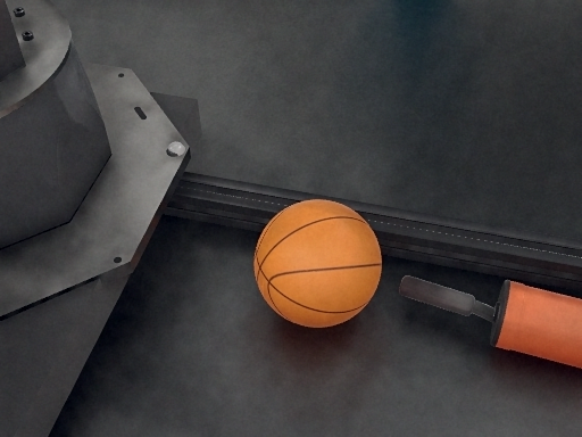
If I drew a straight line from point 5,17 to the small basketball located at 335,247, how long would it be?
About 0.176 meters

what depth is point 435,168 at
About 0.463 meters

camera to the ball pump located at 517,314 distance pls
About 0.352 meters

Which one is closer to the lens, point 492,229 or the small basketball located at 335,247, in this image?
The small basketball located at 335,247

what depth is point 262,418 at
About 0.350 meters

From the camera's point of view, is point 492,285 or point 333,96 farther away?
Point 333,96

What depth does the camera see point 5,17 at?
About 0.314 meters

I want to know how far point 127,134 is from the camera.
About 0.414 meters

